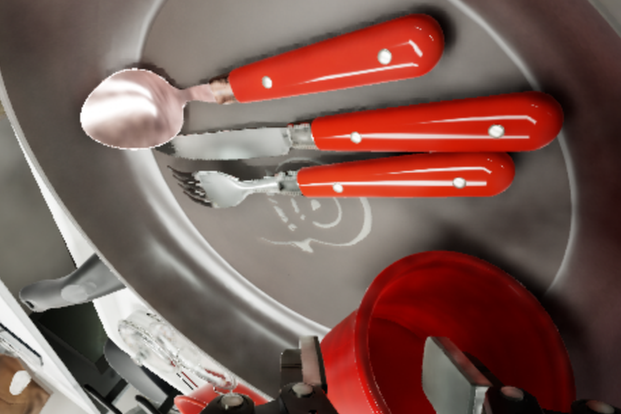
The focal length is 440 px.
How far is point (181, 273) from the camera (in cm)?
33.4
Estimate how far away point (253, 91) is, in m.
0.18
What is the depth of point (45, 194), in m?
0.37
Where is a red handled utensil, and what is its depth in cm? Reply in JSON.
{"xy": [120, 120], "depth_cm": 24.7}
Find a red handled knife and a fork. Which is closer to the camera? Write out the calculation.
Red handled knife: pixel (502, 117), depth ≈ 13.7 cm
Fork: pixel (443, 177), depth ≈ 16.2 cm
Depths: 13.7 < 16.2
Answer: red handled knife
